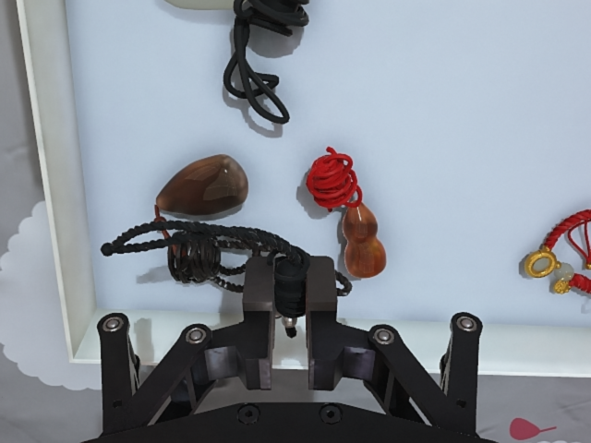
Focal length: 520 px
From where the picture was taken, the red string bracelet @ (537, 258) is about 0.229 m away.
The camera's distance to the orange gourd pendant @ (358, 247) comes out to 0.211 m.
From the viewpoint of this photo, the brown pendant @ (221, 172) is 0.189 m away.
The estimated distance from the pale green pendant @ (272, 21) to pixel (272, 147) is 0.050 m.
Of pixel (272, 147) and the pale green pendant @ (272, 21), the more distant from the viewpoint is pixel (272, 147).
distance from pixel (232, 35) to the red string bracelet @ (537, 258) is roughly 0.159 m
Along the camera's viewing axis, pixel (115, 339) is 0.123 m out.
